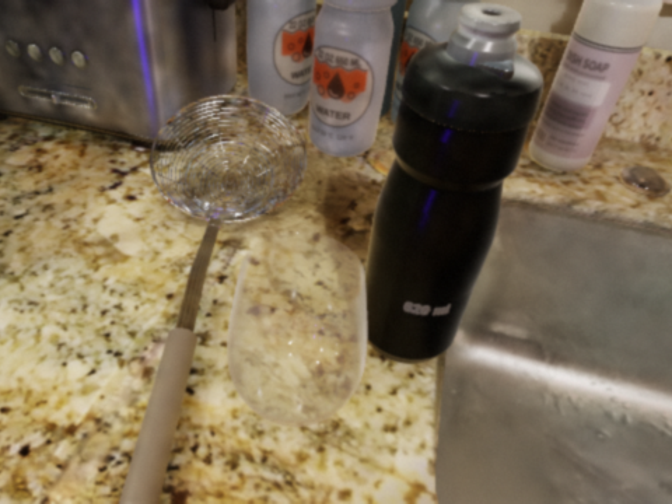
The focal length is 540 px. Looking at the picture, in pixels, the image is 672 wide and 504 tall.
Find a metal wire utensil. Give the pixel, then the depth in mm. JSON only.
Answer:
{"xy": [153, 473], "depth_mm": 285}

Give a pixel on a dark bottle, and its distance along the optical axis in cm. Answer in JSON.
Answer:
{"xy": [431, 213], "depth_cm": 29.3}

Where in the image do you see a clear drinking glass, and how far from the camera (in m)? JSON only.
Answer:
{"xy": [284, 373], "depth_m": 0.281}

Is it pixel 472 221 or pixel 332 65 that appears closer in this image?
pixel 472 221

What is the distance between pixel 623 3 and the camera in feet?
1.577

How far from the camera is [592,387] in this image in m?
0.677

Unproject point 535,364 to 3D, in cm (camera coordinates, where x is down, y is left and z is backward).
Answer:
(13.8, -24.3, -68.6)

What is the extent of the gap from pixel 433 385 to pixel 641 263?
343 mm

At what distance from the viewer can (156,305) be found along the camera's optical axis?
398mm

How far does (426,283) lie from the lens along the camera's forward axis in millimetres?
320

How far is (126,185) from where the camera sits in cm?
50.5

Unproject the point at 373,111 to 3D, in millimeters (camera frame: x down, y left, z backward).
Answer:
(-139, -36, -543)

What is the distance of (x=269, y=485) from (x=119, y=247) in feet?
0.779

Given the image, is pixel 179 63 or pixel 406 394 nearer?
pixel 406 394

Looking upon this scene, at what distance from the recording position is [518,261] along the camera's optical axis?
0.622 m

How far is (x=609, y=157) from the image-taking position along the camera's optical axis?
624 mm

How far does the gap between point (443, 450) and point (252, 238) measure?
32.3cm

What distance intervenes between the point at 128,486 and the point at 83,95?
0.390m

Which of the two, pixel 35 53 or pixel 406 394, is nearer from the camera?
pixel 406 394

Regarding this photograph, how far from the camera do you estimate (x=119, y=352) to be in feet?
1.193
